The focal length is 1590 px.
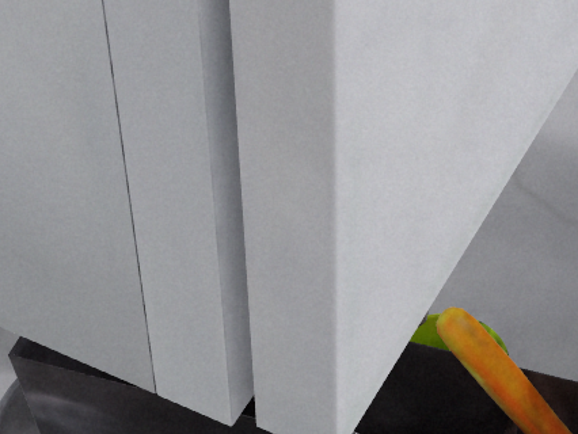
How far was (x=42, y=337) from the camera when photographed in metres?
0.35

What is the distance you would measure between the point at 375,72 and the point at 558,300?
0.59 meters

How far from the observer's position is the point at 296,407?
1.059ft

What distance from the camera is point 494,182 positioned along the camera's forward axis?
0.37 metres

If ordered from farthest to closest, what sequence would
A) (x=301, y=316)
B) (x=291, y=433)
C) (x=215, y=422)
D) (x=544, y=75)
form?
(x=215, y=422) → (x=544, y=75) → (x=291, y=433) → (x=301, y=316)

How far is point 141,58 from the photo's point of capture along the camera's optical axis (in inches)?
10.66

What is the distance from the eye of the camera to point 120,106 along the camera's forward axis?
282mm

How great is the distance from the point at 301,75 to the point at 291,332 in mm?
67

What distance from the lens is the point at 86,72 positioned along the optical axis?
11.07 inches

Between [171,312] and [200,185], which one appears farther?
[171,312]

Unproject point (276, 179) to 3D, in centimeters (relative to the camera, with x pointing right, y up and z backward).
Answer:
(-0.2, 0.7, -27.8)

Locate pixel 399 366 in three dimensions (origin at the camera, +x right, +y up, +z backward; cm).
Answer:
(4.4, -5.9, -62.8)

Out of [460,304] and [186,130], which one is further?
[460,304]

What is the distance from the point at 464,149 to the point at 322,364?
61 millimetres

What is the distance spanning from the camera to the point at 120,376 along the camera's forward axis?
0.35m

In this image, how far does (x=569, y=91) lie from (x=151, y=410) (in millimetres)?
443

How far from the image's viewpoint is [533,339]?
82.8cm

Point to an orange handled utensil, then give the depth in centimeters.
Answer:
(542, 418), 59.7 centimeters
